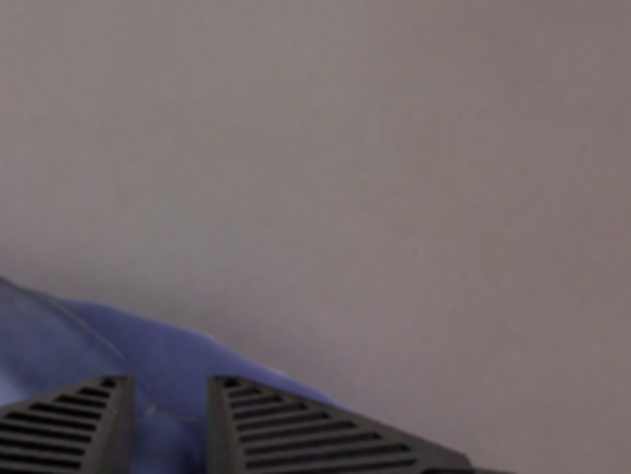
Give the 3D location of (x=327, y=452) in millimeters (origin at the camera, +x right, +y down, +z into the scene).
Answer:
(1, 22, 119)

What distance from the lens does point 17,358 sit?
17.5cm

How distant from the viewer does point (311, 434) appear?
0.125m

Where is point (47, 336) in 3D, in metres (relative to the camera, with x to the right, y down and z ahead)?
(-0.041, 0.015, 0.176)

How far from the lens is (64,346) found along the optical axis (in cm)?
17.4

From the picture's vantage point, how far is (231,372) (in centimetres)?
17.2

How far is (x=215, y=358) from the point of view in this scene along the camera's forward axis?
0.175 metres

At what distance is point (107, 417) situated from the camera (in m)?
0.130

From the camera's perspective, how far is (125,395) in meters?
0.141

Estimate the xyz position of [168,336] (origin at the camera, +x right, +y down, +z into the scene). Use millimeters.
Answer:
(-23, 16, 179)

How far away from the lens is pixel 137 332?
180 millimetres

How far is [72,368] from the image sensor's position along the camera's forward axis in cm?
17.0
